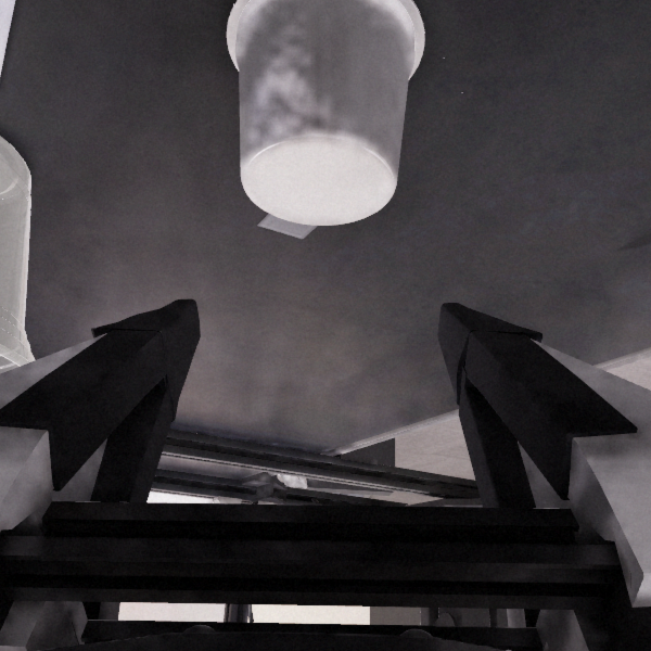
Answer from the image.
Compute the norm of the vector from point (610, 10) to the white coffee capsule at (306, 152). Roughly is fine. About 8 centimeters.
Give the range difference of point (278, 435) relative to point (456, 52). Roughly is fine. It's 38 centimeters deeper.
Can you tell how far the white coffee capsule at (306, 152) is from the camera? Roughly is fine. Around 14 centimeters.
